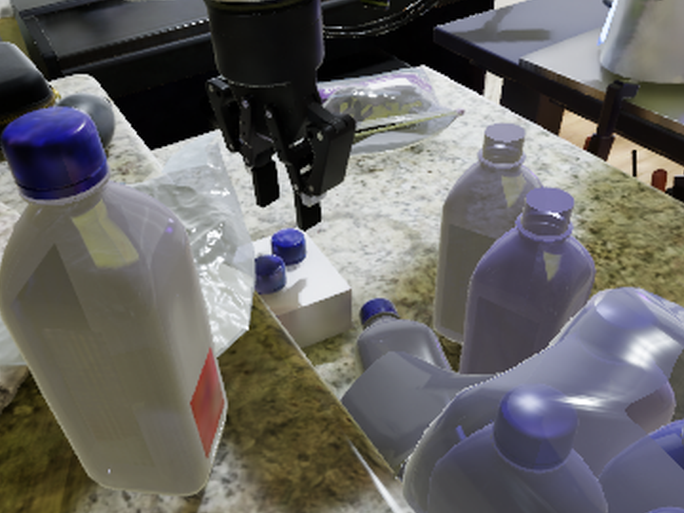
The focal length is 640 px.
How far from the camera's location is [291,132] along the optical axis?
0.457 m

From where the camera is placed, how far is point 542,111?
105.7 centimetres

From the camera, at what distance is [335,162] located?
1.483 ft

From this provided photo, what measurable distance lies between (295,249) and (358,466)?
25.5cm

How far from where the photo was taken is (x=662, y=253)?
608 mm

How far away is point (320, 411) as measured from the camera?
334 millimetres

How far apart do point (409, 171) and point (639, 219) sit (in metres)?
0.239

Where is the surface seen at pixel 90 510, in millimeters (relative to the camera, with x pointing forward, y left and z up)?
(291, 121, -122)

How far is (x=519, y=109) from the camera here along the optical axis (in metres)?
1.083

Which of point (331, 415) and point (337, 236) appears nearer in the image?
point (331, 415)

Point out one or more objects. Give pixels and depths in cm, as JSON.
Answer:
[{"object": "translucent bottle", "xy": [135, 285], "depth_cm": 21.7}]

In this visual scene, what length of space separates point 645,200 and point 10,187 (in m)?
0.603

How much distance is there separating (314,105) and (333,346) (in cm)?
19.7

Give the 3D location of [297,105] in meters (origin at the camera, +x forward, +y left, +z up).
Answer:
(0.439, 0.031, 0.101)

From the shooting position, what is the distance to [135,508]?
0.957 feet

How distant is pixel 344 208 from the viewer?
688 millimetres
